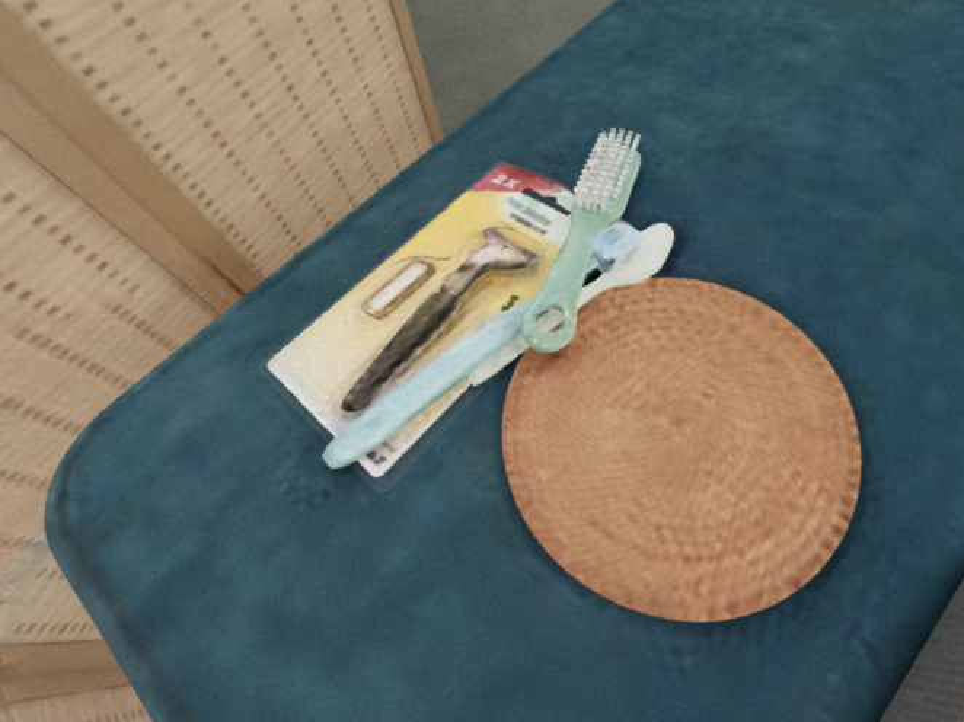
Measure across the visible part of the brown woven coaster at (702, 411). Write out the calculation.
True span: about 15.7 cm
Opposite edges: (550, 556), (818, 348)
Span in the image = sqrt((818 - 550)^2 + (556 - 348)^2) = 339 px
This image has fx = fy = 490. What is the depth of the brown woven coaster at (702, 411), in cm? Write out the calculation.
Distance = focal length * true span / span in the image = 490 * 15.7 / 339 = 22.7 cm
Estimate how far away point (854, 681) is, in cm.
17.3
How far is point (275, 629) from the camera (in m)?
0.194
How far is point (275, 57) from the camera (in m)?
0.613
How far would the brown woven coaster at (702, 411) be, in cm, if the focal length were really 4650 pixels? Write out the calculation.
Distance = focal length * true span / span in the image = 4650 * 15.7 / 339 = 215.4 cm
